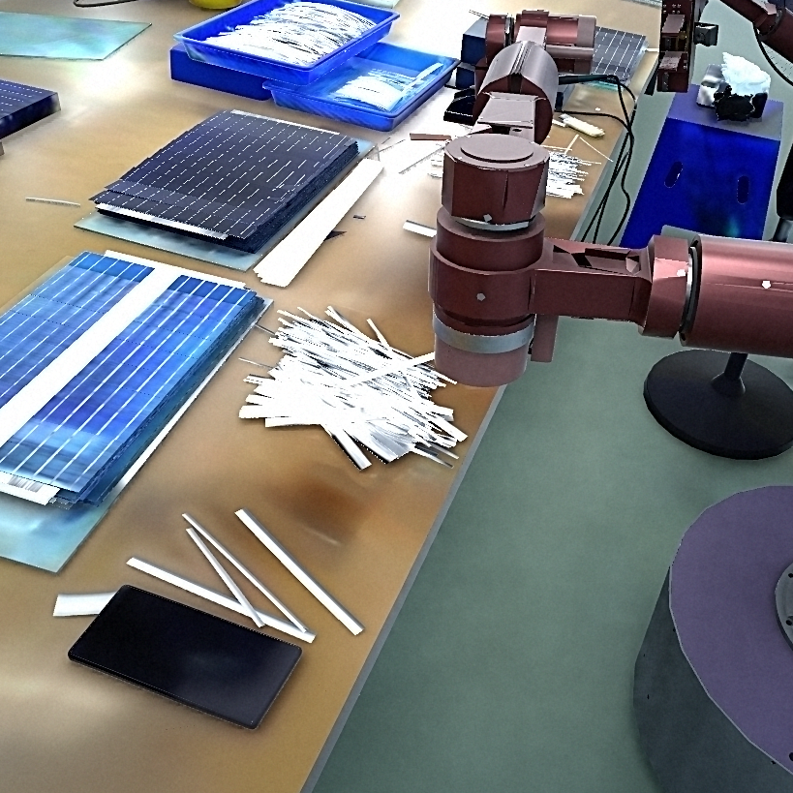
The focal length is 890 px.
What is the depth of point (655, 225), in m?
2.363
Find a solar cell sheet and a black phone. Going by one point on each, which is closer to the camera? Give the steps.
Solar cell sheet: pixel (216, 162), depth ≈ 118.4 cm
Black phone: pixel (254, 670), depth ≈ 62.4 cm
Compare the depths: 62.4 < 118.4
Closer: black phone
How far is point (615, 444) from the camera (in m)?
1.962
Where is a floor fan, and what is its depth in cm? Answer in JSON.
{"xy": [698, 381], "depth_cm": 209.4}
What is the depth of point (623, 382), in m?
2.141
